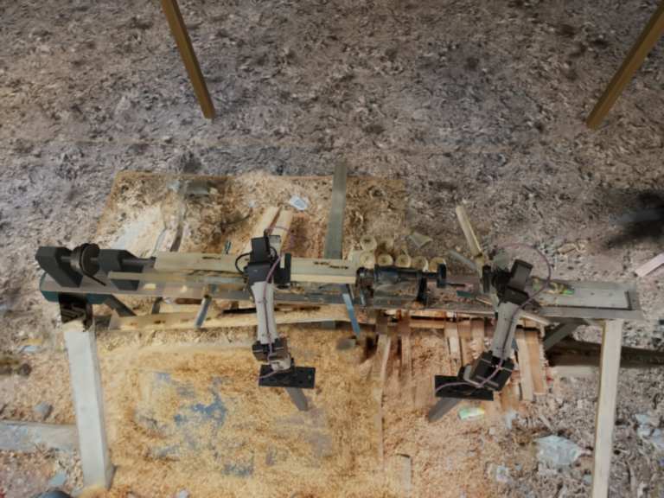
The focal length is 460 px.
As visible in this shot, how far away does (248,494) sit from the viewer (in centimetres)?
224.6

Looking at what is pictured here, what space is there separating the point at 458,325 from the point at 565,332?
503 millimetres

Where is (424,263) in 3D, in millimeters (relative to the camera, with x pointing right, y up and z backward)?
(378, -59, -1899)

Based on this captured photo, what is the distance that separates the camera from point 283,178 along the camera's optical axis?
3.153 meters

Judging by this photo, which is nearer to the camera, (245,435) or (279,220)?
(245,435)

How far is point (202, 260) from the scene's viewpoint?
177.5 centimetres

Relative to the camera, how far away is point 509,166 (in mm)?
3139

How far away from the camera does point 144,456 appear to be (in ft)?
7.513

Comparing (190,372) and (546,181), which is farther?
(546,181)

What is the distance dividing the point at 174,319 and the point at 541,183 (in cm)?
243.2

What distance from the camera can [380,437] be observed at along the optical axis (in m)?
2.308

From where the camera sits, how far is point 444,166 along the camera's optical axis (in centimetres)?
315.2

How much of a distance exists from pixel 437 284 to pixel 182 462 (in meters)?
1.541

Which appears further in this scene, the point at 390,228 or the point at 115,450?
the point at 390,228

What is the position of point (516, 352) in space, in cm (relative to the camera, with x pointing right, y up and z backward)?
(90.0, -50.4, -225.7)

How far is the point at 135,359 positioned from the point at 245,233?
0.965 metres

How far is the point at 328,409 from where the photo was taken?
2.360m
